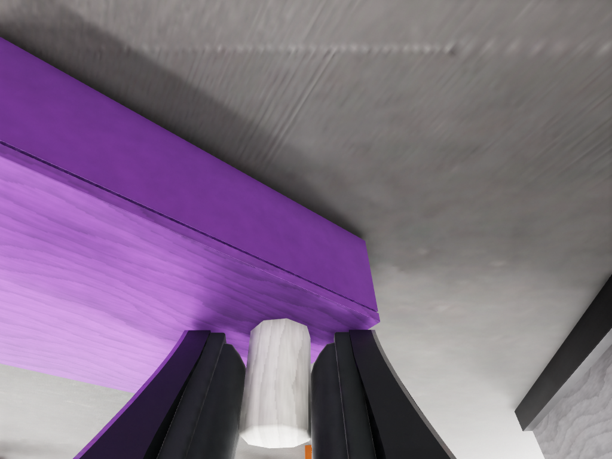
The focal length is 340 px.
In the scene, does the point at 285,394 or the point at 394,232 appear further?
the point at 394,232

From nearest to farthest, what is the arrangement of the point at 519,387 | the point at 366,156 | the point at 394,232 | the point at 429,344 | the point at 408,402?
1. the point at 408,402
2. the point at 366,156
3. the point at 394,232
4. the point at 429,344
5. the point at 519,387

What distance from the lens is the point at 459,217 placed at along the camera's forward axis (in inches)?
4.36

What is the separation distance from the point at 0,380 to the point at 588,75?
292 millimetres

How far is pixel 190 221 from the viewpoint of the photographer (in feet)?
0.24

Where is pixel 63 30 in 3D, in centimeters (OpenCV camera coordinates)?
(-5.2, -4.3, 7.3)

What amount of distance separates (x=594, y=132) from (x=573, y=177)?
0.01m

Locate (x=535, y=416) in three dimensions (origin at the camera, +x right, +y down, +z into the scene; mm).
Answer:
(138, 112, 204)

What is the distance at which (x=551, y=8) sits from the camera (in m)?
0.07

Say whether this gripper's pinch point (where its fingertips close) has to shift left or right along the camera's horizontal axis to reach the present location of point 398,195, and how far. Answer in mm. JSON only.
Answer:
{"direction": "right", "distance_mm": 36}

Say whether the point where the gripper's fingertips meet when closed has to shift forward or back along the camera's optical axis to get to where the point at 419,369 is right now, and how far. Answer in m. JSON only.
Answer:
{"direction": "forward", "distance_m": 0.092}

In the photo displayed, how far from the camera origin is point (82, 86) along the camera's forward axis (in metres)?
0.08

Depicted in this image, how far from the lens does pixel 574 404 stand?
174mm

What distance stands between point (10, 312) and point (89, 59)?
6.8 centimetres

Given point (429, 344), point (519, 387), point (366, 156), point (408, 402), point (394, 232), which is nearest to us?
point (408, 402)

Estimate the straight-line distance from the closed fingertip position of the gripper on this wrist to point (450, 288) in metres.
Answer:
0.08

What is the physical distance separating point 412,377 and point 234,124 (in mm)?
174

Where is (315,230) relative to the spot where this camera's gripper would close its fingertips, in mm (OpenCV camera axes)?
(10, -37, 5)

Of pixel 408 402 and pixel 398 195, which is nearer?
pixel 408 402

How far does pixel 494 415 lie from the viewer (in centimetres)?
24.0

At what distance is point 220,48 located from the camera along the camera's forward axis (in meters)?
0.08

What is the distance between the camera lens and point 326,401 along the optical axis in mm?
74

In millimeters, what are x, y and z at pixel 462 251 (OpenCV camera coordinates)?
(56, 8, 122)

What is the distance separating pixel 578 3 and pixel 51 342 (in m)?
0.16

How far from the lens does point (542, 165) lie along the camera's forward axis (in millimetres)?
97

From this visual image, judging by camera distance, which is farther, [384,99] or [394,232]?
[394,232]
